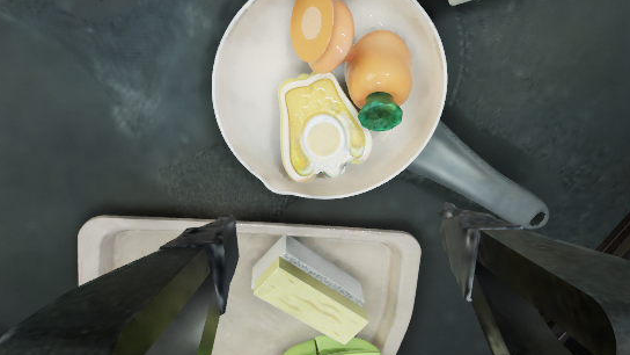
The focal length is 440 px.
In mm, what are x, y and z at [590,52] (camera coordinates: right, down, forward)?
(158, -71, 250)

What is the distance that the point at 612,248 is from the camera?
1.028 ft

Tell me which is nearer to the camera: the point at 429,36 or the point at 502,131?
the point at 429,36

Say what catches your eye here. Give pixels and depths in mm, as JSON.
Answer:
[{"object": "orange toy vegetable", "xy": [382, 60], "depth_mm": 217}]

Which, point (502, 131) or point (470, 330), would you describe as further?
point (470, 330)

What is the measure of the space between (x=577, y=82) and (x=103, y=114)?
0.895 ft

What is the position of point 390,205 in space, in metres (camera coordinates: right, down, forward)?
(0.050, 0.019, 0.289)

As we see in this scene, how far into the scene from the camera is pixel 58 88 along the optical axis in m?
0.240

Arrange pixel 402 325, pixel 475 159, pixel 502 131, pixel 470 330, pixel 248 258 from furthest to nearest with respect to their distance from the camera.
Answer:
pixel 470 330 → pixel 402 325 → pixel 248 258 → pixel 502 131 → pixel 475 159

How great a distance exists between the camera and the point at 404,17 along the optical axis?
224mm

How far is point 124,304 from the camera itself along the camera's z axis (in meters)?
0.082

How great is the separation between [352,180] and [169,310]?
17.4 centimetres

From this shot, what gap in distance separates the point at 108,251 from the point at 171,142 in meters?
0.085

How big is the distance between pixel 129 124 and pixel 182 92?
0.120 feet

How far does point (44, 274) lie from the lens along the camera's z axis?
295mm

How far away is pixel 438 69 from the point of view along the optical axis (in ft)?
0.733

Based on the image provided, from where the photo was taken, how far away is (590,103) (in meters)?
0.265

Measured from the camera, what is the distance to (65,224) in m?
0.279
